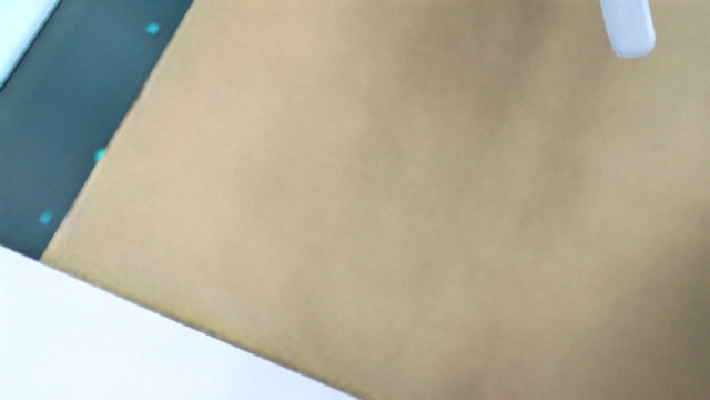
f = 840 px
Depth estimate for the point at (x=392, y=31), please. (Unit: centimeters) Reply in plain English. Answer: The depth is 29.3 cm.
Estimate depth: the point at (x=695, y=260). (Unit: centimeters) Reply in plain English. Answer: It's about 25.6 cm away.
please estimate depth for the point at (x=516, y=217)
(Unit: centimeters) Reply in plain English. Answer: That's 26.5 cm.
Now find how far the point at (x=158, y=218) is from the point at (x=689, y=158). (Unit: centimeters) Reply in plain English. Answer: My estimate is 17.2 cm.
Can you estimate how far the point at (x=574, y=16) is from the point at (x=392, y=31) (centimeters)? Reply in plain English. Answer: Best guess: 6.3 cm.
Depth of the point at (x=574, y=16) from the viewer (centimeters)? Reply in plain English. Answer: Looks like 29.1 cm.
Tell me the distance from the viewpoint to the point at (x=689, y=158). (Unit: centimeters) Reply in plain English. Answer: About 26.9 cm.
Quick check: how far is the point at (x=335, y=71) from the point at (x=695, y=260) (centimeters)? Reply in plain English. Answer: Approximately 13.1 cm.
